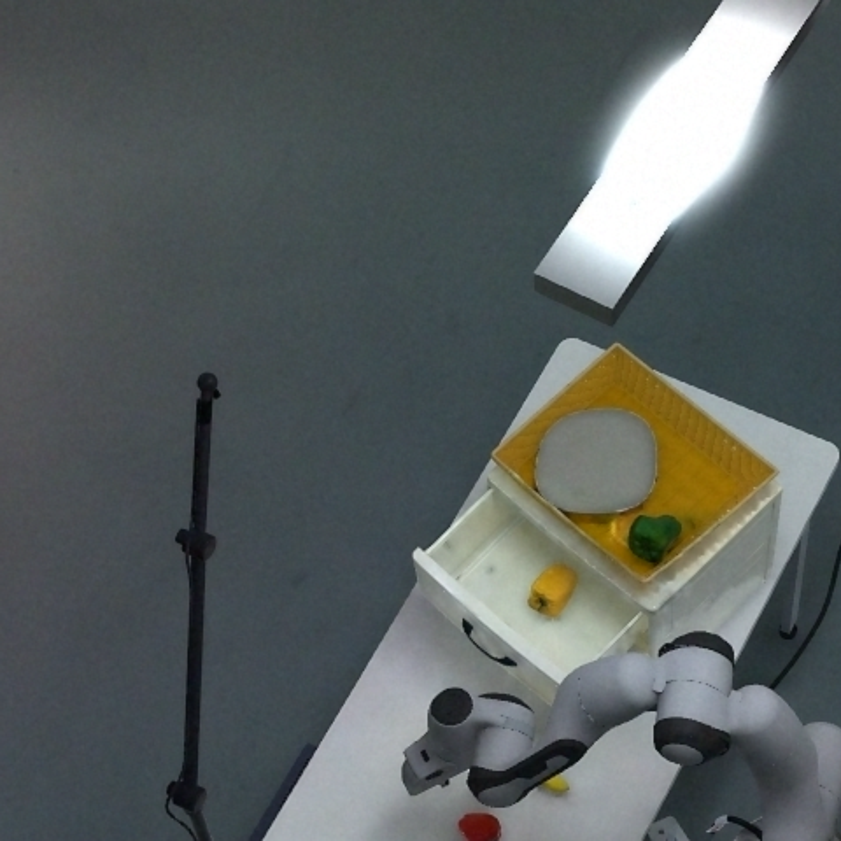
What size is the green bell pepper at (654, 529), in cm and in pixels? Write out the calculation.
Physical size ≈ 9.0 cm
Edges: (634, 555), (667, 515)
Apparent size = sqrt((667 - 634)^2 + (555 - 515)^2) = 52 px
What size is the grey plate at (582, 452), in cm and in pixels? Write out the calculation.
Physical size ≈ 21.5 cm
Edges: (536, 461), (657, 461)
Apparent size = 657 - 536 = 121 px
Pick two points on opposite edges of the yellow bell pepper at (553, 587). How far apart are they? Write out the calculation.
Physical size ≈ 9.6 cm
Edges: (538, 611), (567, 567)
Apparent size = sqrt((567 - 538)^2 + (611 - 567)^2) = 53 px
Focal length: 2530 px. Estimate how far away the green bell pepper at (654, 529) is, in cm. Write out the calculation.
Depth = focal length * physical size / apparent size = 2530 * 9.0 / 52 = 437.9 cm
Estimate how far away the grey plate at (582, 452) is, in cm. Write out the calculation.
Depth = focal length * physical size / apparent size = 2530 * 21.5 / 121 = 449.5 cm
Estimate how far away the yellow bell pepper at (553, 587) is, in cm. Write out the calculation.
Depth = focal length * physical size / apparent size = 2530 * 9.6 / 53 = 458.3 cm
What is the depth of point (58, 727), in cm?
546.2
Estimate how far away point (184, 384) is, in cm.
591.2
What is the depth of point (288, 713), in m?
5.47
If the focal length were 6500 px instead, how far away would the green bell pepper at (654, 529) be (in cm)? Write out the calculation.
Depth = focal length * physical size / apparent size = 6500 * 9.0 / 52 = 1125.0 cm
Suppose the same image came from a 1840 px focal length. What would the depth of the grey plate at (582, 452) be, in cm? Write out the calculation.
Depth = focal length * physical size / apparent size = 1840 * 21.5 / 121 = 326.9 cm
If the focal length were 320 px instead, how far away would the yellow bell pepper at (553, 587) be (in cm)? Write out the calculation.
Depth = focal length * physical size / apparent size = 320 * 9.6 / 53 = 58.0 cm
